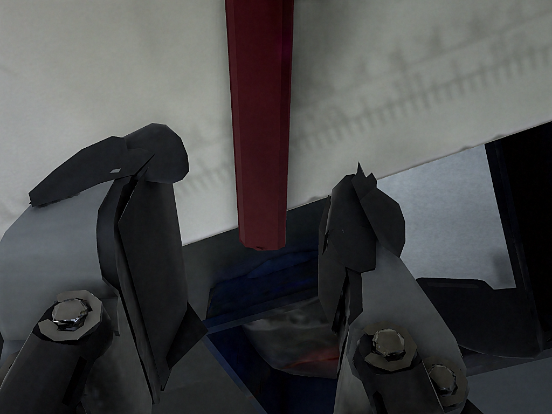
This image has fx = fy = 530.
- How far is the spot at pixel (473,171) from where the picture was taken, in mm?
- 546 mm
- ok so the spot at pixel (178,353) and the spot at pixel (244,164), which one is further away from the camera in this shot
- the spot at pixel (244,164)
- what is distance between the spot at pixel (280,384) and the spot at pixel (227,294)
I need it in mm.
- 359 mm
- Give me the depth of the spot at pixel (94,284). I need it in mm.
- 83 mm
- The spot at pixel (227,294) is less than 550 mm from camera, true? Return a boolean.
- false
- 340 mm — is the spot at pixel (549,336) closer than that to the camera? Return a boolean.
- false
